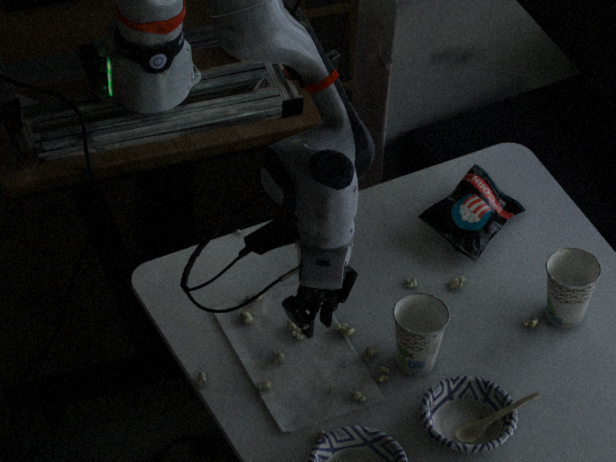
Q1. Give the depth of the spoon near x=468, y=435 relative to the camera. A rough figure will do. Don't use digits.
A1. three hundred seventy-three centimetres

Q2. Estimate the true distance between the spoon near x=468, y=435 and pixel x=332, y=13. A rough figure will do. Don't use digits.
A2. one hundred sixty-eight centimetres

Q3. The long cord near x=87, y=159 — depth? A rough figure will do. Don't use digits.
A3. four hundred twelve centimetres

Q4. What's the spatial distance between the black popcorn bag near x=463, y=228 and the paper cup near x=561, y=265? A rough figure will do. Don't use digits.
A4. nineteen centimetres

Q5. Check which of pixel x=266, y=378 and pixel x=332, y=13 is farther from the camera.
A5. pixel x=332, y=13

Q6. Estimate the true distance between pixel x=118, y=301 and the long cord near x=87, y=159. A rough figure will do. Don't use digits.
A6. sixty-nine centimetres

Q7. The paper cup near x=561, y=265 is less than 500 centimetres from camera, true? Answer yes or no.
A7. yes

